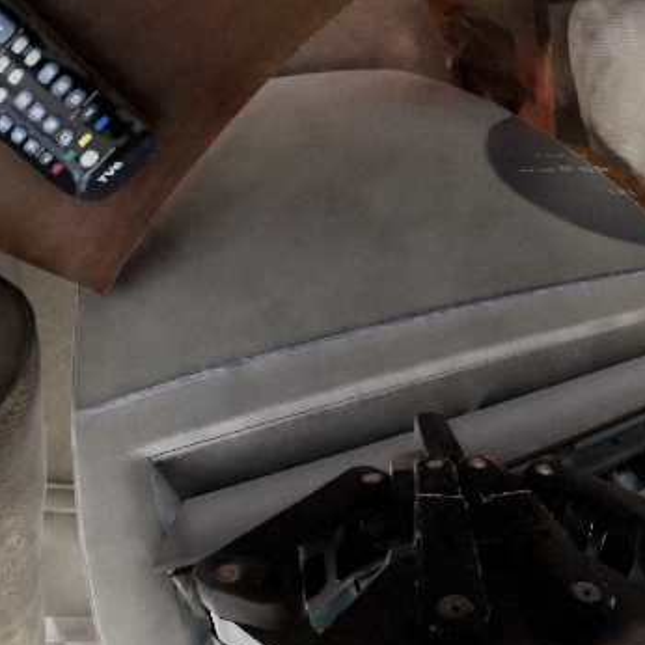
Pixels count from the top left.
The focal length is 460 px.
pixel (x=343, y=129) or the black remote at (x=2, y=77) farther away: pixel (x=343, y=129)
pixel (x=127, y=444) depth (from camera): 8 inches
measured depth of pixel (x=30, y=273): 31 inches
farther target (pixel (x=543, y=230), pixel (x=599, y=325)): pixel (x=543, y=230)
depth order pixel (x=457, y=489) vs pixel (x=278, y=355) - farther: pixel (x=278, y=355)
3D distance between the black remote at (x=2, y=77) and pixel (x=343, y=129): 12 inches
